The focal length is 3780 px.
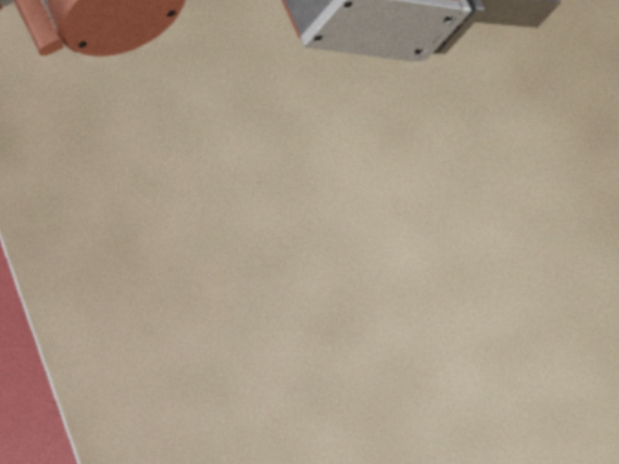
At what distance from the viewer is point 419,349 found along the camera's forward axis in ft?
9.311

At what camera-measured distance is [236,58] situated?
2.981m

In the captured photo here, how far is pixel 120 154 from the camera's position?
2.933 meters

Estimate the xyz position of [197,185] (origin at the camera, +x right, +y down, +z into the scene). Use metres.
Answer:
(-0.086, -0.036, 2.917)

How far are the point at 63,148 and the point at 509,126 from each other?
0.348 meters

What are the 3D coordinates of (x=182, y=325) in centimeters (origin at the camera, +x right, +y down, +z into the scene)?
(-9.6, 7.1, 285.0)

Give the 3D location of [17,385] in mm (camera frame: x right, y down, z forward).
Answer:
(-191, 100, 2474)

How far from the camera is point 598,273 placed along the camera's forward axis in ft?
9.427

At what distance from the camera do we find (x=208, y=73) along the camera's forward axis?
9.755ft

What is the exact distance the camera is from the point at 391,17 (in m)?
1.903

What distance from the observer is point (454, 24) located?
193.0 centimetres

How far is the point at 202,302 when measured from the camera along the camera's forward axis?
9.386ft

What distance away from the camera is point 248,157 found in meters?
2.931
